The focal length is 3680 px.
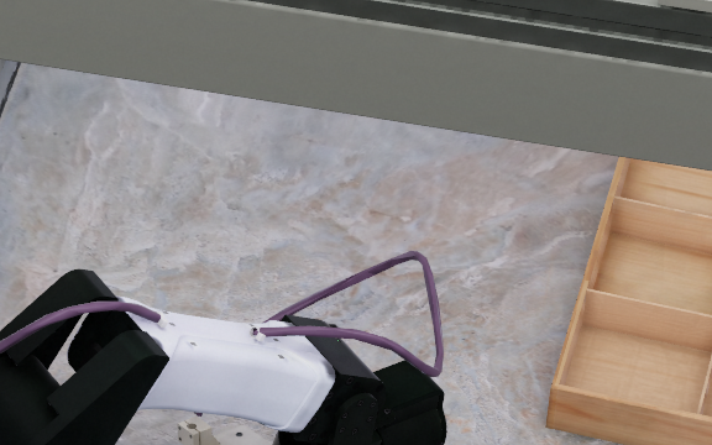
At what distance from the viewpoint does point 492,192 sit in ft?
9.916

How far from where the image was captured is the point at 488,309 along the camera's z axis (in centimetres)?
292.6

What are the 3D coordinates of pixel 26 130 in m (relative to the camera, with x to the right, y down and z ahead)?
(-0.272, -0.076, 3.047)

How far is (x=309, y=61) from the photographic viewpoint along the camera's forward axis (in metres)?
1.776

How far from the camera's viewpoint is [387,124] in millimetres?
3075

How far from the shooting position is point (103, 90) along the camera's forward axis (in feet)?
10.126

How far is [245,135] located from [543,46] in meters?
1.323

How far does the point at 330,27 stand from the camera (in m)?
1.759

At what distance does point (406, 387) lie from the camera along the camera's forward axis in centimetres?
254.7

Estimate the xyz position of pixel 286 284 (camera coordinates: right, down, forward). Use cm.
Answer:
(-5.6, 5.0, 293.4)

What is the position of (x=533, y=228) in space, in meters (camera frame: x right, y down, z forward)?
(0.144, 0.005, 2.995)

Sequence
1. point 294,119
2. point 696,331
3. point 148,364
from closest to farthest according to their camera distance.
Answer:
point 148,364, point 696,331, point 294,119

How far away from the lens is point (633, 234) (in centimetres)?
298.3

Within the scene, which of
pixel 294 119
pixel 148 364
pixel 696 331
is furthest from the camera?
pixel 294 119

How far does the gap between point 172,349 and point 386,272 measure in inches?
25.42

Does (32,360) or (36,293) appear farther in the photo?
(36,293)

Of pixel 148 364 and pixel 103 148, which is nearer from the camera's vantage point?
pixel 148 364

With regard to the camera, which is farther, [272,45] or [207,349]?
[207,349]

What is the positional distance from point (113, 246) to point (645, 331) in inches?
17.00

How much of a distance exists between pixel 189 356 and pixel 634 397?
613 millimetres

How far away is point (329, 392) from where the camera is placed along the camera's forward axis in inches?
96.30

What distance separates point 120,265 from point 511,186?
1.094 ft

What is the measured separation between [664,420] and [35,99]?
0.626 m
